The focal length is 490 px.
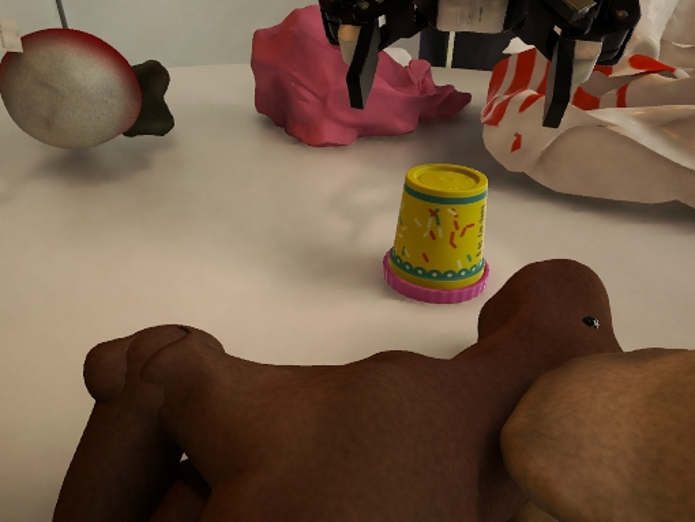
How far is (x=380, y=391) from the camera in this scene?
0.097 metres

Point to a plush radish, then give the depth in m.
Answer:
(53, 90), 0.309 m

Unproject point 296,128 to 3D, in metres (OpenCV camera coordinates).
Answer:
(-0.046, -0.120, 0.442)

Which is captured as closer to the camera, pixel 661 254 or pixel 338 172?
pixel 661 254

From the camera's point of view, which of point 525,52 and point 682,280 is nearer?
point 682,280

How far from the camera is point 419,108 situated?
0.481 meters

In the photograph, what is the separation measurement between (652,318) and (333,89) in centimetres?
30.2

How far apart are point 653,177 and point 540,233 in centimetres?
9.3

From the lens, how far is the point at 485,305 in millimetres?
171

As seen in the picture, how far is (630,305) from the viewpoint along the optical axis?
230 millimetres

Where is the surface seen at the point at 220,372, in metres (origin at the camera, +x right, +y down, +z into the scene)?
(-0.027, 0.023, 0.103)

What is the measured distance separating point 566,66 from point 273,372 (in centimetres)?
19.0

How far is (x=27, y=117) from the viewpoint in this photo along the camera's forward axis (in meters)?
0.323

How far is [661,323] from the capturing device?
0.219 metres

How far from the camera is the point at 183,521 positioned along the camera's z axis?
0.106 m

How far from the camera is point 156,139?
1.466 ft

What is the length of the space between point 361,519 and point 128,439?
5.7 centimetres

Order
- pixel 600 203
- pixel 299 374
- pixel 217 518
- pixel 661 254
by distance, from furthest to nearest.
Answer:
pixel 600 203 → pixel 661 254 → pixel 299 374 → pixel 217 518
